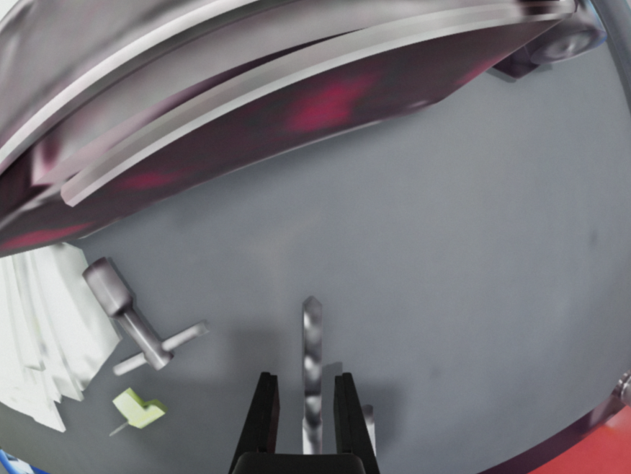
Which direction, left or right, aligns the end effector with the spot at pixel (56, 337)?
Left
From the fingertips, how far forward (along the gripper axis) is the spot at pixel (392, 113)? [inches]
0.6 inches
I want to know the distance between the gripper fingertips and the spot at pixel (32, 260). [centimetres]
17.4 centimetres
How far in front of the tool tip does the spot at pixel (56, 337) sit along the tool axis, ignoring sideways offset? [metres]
0.008 metres
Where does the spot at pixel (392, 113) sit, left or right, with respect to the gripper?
Right
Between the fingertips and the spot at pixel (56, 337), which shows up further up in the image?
The spot at pixel (56, 337)
